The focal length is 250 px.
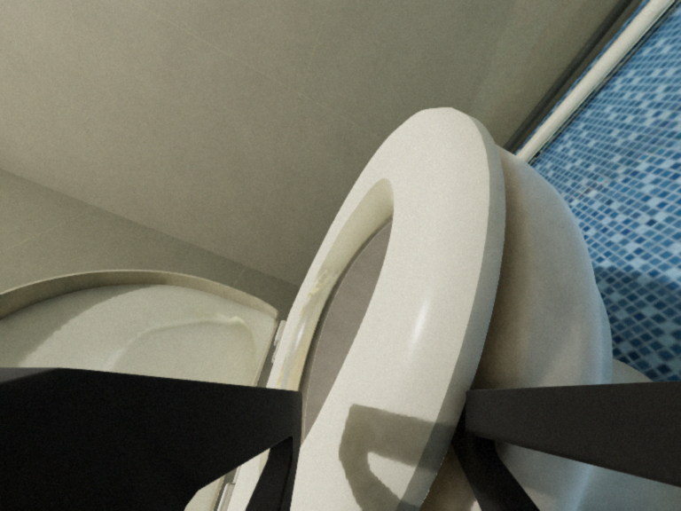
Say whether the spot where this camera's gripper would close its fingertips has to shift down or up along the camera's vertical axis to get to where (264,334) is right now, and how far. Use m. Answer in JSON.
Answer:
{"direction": "down", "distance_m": 0.096}

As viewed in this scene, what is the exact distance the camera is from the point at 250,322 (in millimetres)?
477

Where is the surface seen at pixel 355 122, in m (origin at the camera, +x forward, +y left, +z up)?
(0.731, -0.043, 0.392)

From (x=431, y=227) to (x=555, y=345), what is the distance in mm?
56

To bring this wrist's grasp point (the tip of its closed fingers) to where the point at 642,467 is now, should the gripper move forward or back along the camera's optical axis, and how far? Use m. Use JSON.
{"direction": "back", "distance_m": 0.049}

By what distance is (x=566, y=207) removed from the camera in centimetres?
11.4

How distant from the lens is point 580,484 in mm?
80

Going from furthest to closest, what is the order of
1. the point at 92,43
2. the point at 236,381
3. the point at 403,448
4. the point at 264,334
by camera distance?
the point at 92,43 → the point at 264,334 → the point at 236,381 → the point at 403,448

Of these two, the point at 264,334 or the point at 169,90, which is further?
the point at 169,90

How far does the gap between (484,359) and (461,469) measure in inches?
1.35

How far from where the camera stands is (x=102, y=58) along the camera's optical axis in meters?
0.69

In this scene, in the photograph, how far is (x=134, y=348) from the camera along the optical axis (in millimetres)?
393

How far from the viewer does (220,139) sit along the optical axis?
78.9cm

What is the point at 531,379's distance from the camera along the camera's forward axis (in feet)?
0.25

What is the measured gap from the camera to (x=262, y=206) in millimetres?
910

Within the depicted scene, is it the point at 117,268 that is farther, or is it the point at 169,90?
the point at 117,268

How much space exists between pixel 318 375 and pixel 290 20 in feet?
2.66

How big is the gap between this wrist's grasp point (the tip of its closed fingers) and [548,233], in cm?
9.3

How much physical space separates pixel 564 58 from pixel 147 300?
1085mm

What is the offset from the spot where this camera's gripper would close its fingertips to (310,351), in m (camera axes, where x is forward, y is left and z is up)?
(0.296, 0.056, -0.095)

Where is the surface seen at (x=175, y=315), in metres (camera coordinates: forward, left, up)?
(0.448, 0.300, -0.108)

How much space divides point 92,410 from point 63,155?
1.32 metres

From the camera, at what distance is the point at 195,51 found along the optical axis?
0.67 m

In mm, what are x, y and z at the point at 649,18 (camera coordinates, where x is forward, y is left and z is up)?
(446, -558, 428)

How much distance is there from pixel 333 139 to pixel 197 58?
42.0 centimetres

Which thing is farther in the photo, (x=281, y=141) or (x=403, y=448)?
(x=281, y=141)

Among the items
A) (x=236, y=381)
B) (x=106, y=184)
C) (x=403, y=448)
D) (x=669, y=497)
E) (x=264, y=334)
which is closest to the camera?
(x=403, y=448)
